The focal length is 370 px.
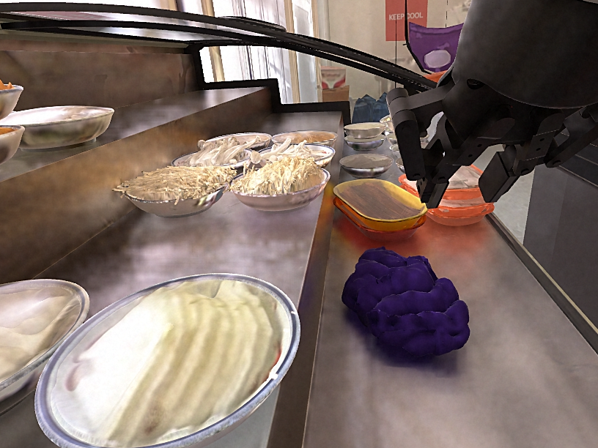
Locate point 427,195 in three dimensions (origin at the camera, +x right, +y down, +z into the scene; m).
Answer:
(0.093, -0.021, 0.257)

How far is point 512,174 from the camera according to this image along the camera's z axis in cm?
23.6

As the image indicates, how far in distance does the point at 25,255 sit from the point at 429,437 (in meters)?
0.399

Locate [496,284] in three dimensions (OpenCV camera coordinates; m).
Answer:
(0.257, 0.078, 0.463)

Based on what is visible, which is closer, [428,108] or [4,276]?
[428,108]

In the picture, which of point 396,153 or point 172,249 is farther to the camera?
point 396,153

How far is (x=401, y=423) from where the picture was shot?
1.011 feet

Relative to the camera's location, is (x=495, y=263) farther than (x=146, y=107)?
No

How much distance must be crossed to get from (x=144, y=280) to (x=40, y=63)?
617 millimetres

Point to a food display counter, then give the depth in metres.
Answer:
[66, 25], 0.651 metres

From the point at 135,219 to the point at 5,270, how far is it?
16.5 cm

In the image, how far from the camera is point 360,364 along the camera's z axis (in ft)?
1.215

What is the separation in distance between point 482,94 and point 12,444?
308mm

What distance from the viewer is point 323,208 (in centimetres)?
53.1

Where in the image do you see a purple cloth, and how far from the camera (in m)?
(441,326), 0.355 m

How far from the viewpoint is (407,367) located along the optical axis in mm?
360

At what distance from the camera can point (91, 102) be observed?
0.854m

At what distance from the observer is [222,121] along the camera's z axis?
34.66 inches

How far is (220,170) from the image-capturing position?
49.1cm
